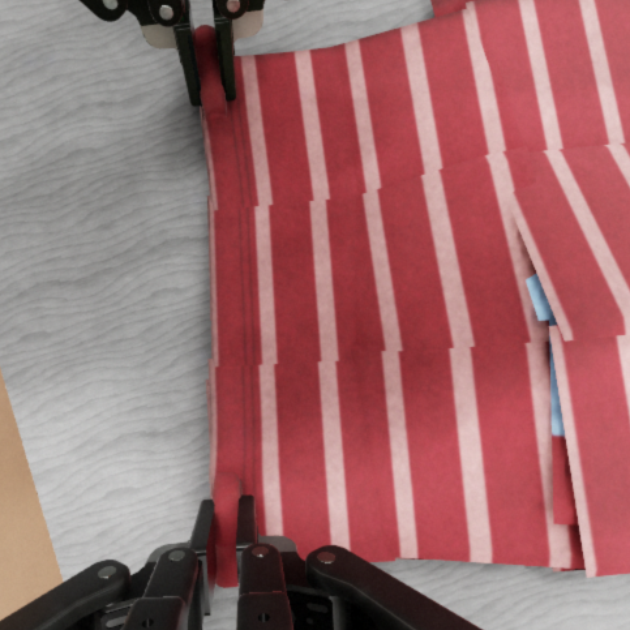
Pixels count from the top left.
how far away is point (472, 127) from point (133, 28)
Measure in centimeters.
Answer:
Roughly 17.1 centimeters in a straight line.
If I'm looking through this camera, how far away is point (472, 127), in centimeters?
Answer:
Around 18.9 centimeters.
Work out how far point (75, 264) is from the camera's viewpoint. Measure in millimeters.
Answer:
Its depth is about 162 millimeters.
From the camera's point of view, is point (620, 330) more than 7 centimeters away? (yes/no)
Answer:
Yes.
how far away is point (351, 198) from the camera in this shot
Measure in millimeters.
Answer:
It's roughly 185 millimeters from the lens.
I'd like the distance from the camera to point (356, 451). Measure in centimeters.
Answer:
The depth is 16.1 centimeters.
